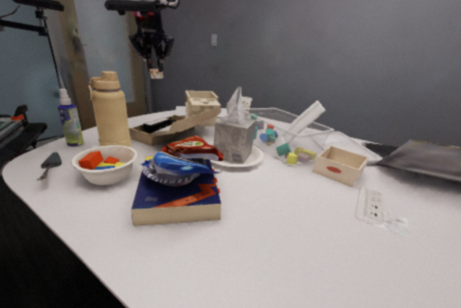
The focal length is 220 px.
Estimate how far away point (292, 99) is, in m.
2.312
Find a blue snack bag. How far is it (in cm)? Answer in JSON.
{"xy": [170, 165], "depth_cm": 42.7}
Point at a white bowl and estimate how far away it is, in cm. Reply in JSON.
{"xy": [126, 157], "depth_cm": 66.4}
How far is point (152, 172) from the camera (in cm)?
54.5
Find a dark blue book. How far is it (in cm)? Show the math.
Position in the image: (151, 205)
Endpoints: (134, 198), (219, 192)
Size in the image = √((219 - 134)² + (198 - 192)²) = 85 px
True size ≈ 18.6 cm
Distance = focal length × true size / size in the image = 220 × 18.6 / 85 = 48.1 cm
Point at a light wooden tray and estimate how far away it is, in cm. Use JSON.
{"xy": [347, 170], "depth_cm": 68.2}
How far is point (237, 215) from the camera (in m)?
0.526
